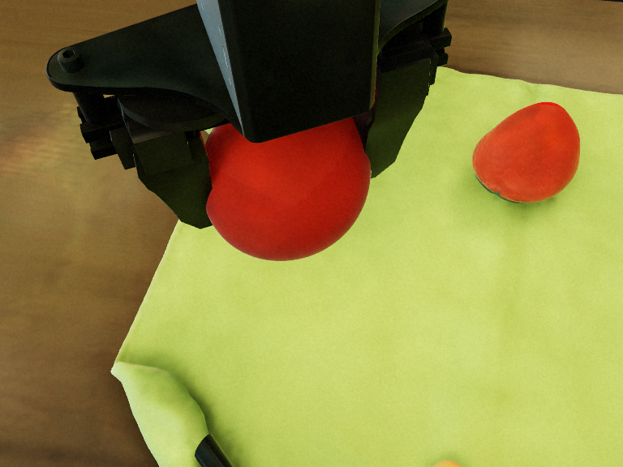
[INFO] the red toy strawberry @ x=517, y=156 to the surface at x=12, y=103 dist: 0.255 metres
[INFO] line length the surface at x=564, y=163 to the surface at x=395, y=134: 0.111 metres
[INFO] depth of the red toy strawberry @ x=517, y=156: 0.257 metres
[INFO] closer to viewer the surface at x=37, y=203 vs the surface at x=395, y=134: the surface at x=395, y=134
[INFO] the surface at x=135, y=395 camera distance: 0.227 metres
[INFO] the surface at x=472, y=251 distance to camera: 0.270 metres
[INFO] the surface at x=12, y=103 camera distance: 0.332 metres
